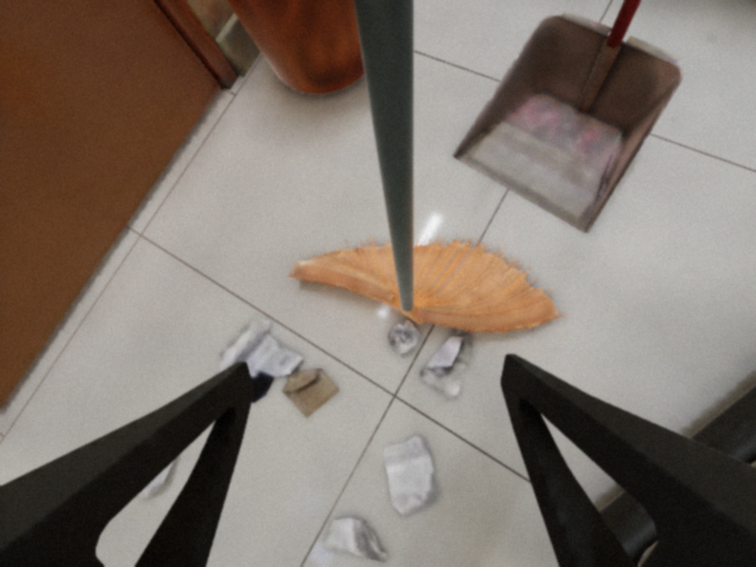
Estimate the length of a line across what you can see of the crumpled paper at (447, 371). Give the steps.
Physical size ≈ 9.6 cm
Edge pixels: (434, 388), (472, 342)
Size in the image = √((472 − 434)² + (388 − 342)²) = 60 px
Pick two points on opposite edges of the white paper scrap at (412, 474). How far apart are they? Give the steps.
Physical size ≈ 7.1 cm
Edge pixels: (388, 480), (433, 470)
Size in the image = √((433 − 388)² + (480 − 470)²) = 46 px
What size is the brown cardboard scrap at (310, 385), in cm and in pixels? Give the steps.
Physical size ≈ 7.5 cm
Edge pixels: (291, 402), (325, 373)
Size in the image = √((325 − 291)² + (402 − 373)²) = 45 px
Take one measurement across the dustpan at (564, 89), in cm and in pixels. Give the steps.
Physical size ≈ 22.7 cm
Edge pixels: (515, 58), (645, 140)
Size in the image = √((645 − 515)² + (140 − 58)²) = 154 px
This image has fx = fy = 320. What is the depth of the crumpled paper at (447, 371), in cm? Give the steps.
Depth = focal length × physical size ÷ size in the image = 320 × 9.6 ÷ 60 = 51.2 cm
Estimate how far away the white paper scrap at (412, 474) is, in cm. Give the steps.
Depth = focal length × physical size ÷ size in the image = 320 × 7.1 ÷ 46 = 49.4 cm
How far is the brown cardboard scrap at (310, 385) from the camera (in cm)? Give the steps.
Depth = focal length × physical size ÷ size in the image = 320 × 7.5 ÷ 45 = 53.3 cm
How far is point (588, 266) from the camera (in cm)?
52.4
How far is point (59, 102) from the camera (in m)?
0.482
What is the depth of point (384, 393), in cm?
53.0
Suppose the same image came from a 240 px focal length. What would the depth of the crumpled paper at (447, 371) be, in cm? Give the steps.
Depth = focal length × physical size ÷ size in the image = 240 × 9.6 ÷ 60 = 38.4 cm
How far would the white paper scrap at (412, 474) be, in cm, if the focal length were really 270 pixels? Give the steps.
Depth = focal length × physical size ÷ size in the image = 270 × 7.1 ÷ 46 = 41.7 cm
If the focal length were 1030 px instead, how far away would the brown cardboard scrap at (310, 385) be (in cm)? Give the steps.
Depth = focal length × physical size ÷ size in the image = 1030 × 7.5 ÷ 45 = 171.7 cm
